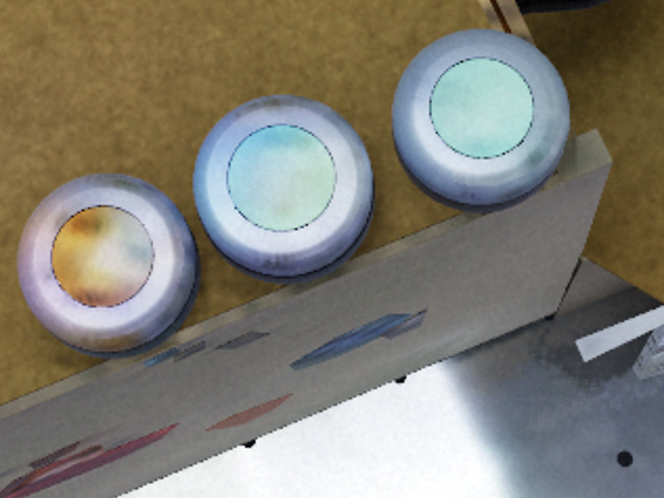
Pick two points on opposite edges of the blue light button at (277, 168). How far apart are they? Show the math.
Real size ≈ 7.6 cm
Endpoints: (254, 98), (314, 278)
Size in pixels = √((314 - 254)² + (278 - 98)²) = 190 px
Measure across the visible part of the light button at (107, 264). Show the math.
Real size ≈ 7.6 cm
Endpoints: (43, 200), (175, 332)
Size in pixels = √((175 - 43)² + (332 - 200)²) = 187 px
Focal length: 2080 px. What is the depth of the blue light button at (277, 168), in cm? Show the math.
Distance from the camera = focal length · real size / size in pixels = 2080 · 7.6 / 190 = 83.2 cm
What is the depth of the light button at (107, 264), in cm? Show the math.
Distance from the camera = focal length · real size / size in pixels = 2080 · 7.6 / 187 = 84.5 cm
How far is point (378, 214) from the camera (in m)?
0.855
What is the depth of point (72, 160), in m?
0.878
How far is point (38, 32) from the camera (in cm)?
89.5
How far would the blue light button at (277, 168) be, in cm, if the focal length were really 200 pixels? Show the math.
Distance from the camera = focal length · real size / size in pixels = 200 · 7.6 / 190 = 8.0 cm
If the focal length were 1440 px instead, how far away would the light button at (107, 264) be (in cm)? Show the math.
Distance from the camera = focal length · real size / size in pixels = 1440 · 7.6 / 187 = 58.5 cm
